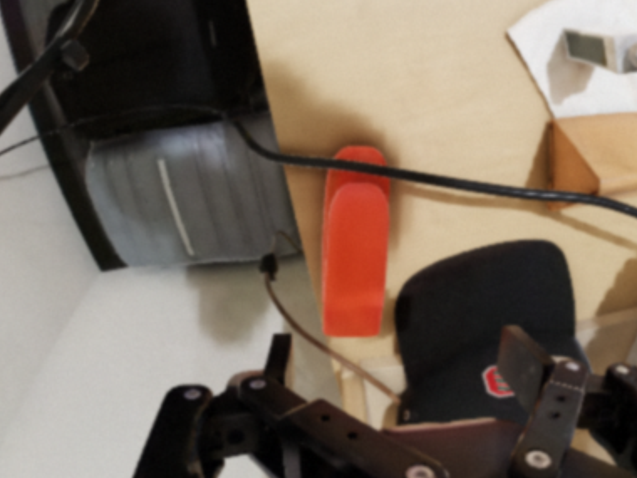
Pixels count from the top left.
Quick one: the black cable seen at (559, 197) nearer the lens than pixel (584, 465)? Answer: No.
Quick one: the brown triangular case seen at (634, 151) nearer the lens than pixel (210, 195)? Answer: Yes.
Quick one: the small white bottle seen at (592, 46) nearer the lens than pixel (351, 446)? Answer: No.
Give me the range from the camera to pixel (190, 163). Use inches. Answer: Roughly 32.4 in.
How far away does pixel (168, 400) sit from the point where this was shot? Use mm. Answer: Roughly 97 mm.
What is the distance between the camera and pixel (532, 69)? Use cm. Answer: Roughly 21.1 cm.
